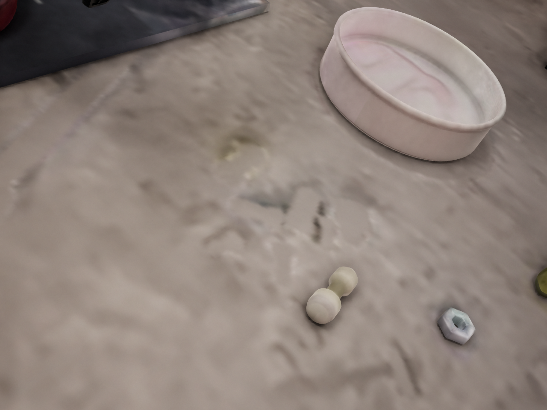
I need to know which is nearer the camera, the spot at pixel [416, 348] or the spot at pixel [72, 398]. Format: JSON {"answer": "spot at pixel [72, 398]"}
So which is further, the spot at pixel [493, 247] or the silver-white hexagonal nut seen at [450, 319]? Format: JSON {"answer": "spot at pixel [493, 247]"}
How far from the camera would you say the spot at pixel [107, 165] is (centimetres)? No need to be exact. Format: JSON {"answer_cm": 27}
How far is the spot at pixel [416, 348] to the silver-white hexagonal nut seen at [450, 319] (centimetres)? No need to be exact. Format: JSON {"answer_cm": 2}
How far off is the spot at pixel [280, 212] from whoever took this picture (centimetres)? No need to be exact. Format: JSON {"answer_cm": 28}
